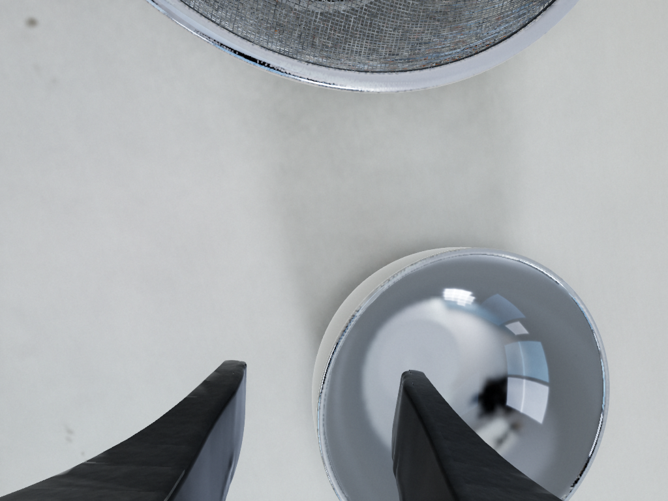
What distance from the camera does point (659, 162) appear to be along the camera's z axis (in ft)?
0.889

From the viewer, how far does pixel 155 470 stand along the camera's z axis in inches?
2.77

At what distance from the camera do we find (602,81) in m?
0.256

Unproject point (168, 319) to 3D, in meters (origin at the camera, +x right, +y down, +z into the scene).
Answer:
(-0.077, 0.032, 0.214)

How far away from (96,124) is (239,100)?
0.062 metres

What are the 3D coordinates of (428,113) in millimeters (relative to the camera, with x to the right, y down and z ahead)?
(48, -69, 233)

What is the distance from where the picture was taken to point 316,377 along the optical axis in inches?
7.51

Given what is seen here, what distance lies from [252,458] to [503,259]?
0.511 ft

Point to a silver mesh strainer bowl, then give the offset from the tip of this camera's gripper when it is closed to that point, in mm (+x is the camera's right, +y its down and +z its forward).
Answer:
(243, 49), offset (-23, -98, 13)

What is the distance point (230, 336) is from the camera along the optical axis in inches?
8.72

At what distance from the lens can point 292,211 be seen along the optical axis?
0.729 feet

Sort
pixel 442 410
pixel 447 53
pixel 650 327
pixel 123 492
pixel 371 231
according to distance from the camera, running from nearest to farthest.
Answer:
1. pixel 123 492
2. pixel 442 410
3. pixel 447 53
4. pixel 371 231
5. pixel 650 327

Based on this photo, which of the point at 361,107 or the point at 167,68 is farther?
the point at 361,107

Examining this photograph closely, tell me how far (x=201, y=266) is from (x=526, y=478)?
169mm

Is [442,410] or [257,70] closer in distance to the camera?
[442,410]

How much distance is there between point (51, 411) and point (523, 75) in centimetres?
28.3

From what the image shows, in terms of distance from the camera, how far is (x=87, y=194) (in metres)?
0.200

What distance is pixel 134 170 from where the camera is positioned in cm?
20.3
